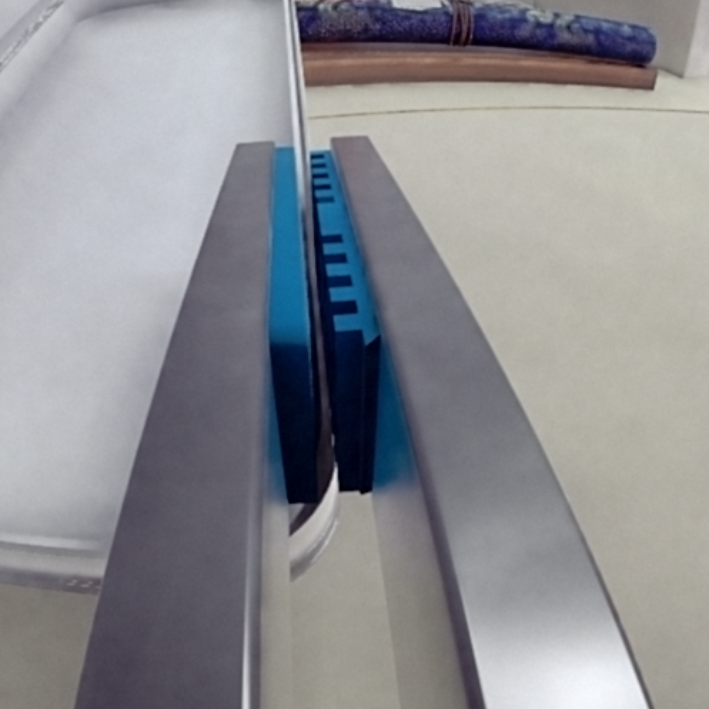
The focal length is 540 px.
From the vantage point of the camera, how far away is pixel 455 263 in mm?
216

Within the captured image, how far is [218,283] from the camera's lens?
0.043 meters

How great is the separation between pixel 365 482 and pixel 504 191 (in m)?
0.240

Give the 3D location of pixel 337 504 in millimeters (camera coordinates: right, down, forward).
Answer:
(-2, 19, 66)

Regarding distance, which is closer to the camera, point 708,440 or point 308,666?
point 308,666

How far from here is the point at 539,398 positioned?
6.64 inches

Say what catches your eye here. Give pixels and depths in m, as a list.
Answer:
- blue patterned roll (347, 20): 0.351 m

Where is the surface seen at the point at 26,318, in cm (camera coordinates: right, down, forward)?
(-5.8, -0.5, 8.3)

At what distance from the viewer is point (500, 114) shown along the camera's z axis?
332mm

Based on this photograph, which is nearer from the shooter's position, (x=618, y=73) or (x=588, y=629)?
(x=588, y=629)

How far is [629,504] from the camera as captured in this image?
0.142m

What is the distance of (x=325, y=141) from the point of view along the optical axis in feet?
0.958

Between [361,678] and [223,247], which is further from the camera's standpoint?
[361,678]

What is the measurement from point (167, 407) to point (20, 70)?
0.500 ft

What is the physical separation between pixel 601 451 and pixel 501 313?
6.5cm

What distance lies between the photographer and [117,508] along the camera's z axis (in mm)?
66

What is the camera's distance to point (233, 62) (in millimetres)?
138

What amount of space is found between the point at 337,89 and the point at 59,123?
0.909 feet
